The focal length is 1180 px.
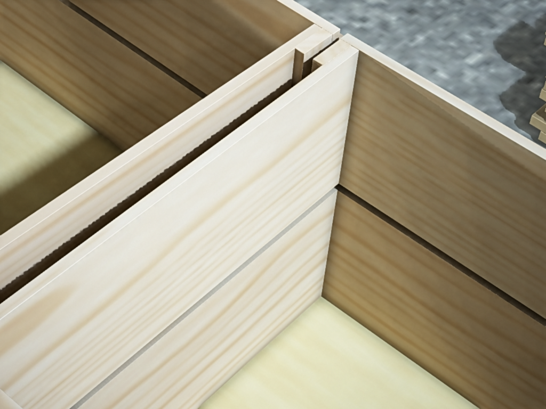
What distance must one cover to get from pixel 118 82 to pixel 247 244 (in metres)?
0.232

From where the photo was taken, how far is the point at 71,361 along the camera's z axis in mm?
597

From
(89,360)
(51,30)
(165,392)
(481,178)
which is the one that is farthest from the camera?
(51,30)

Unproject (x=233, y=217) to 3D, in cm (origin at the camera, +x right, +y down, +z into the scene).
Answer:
(-2.2, 0.7, 65.4)

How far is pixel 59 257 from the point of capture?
59.4 cm

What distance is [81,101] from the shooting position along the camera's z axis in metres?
0.919

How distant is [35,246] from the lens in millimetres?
572

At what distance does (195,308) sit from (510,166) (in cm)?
19.6

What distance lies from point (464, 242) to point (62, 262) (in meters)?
0.257

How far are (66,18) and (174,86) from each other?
112 mm

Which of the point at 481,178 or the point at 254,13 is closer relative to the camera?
the point at 481,178

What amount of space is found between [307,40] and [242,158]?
8.8cm

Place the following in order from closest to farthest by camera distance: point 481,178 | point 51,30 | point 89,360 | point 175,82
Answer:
point 89,360 → point 481,178 → point 175,82 → point 51,30

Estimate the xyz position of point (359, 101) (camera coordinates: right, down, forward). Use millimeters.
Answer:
(51, -60, 689)

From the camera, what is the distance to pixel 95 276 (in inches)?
22.40

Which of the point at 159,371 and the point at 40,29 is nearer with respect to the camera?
the point at 159,371

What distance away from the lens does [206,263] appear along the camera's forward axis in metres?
0.658

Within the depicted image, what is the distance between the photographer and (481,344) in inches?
29.06

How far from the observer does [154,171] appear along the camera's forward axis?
0.618m

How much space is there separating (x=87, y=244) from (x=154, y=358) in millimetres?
135

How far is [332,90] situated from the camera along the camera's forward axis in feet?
2.184

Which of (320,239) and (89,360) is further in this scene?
(320,239)

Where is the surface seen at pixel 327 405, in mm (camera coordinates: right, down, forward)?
(36, 131, 772)
